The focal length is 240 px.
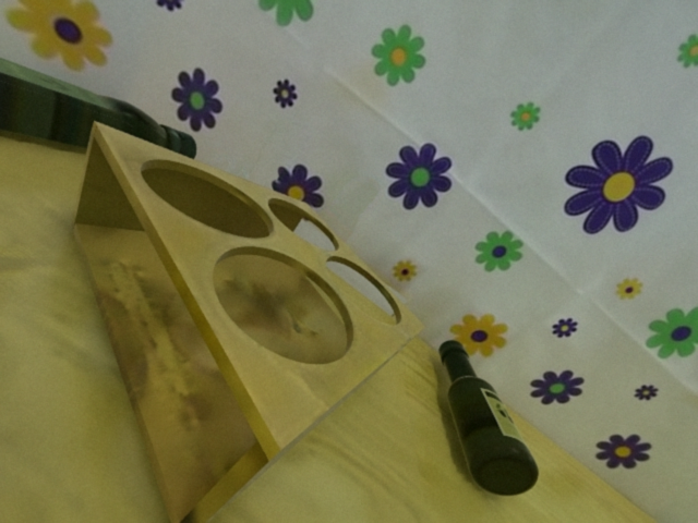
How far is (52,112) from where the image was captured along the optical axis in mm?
163

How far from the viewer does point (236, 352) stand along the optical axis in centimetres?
6.9

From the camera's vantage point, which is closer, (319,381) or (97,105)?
(319,381)

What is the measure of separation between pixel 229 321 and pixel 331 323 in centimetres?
14.8

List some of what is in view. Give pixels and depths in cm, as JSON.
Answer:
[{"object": "dark green oil bottle", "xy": [493, 462], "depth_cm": 17.1}, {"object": "light wooden bottle rack", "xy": [159, 215], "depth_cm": 9.5}]

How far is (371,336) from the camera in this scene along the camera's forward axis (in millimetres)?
126

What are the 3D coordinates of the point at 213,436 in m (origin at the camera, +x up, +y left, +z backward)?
(-0.073, 0.056, -0.099)

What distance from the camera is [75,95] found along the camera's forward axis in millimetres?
172

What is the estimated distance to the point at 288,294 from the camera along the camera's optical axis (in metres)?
0.21

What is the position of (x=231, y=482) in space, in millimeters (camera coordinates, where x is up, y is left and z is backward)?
(-60, 32, -65)

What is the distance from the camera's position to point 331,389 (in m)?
0.08

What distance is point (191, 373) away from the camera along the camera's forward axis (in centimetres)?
11.3

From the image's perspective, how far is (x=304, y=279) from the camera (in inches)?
9.85

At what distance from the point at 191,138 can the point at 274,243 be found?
0.21 m

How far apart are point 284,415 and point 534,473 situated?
21.2 cm

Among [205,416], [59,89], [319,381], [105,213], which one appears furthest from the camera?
[59,89]

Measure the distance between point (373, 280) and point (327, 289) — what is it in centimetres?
7.5

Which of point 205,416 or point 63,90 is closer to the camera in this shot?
point 205,416
